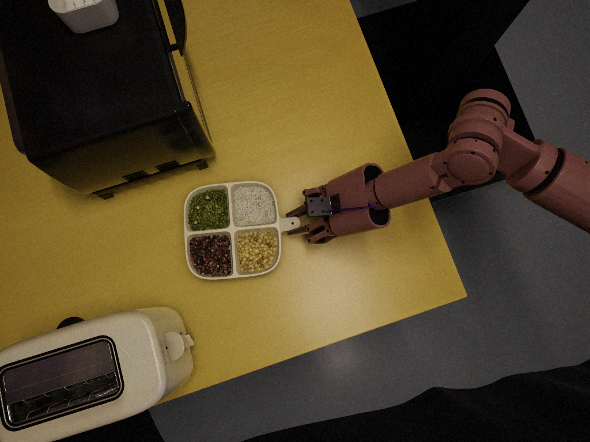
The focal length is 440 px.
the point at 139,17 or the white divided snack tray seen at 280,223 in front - The point at 139,17.
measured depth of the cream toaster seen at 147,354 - 57 cm.
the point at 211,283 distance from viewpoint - 74 cm.
